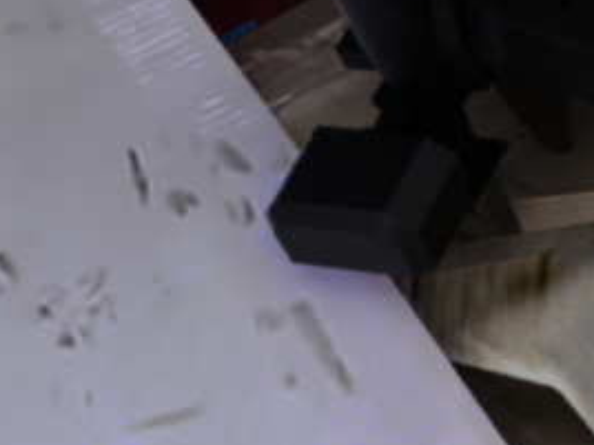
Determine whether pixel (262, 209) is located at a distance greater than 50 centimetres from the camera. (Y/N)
Y
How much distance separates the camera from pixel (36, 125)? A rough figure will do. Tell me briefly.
Roughly 109 centimetres.
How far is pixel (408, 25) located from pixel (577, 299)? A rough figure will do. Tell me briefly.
Close to 11 centimetres.
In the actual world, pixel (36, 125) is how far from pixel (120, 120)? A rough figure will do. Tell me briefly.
Looks like 3 centimetres.
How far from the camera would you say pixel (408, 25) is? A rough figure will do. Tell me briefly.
103 centimetres, roughly.
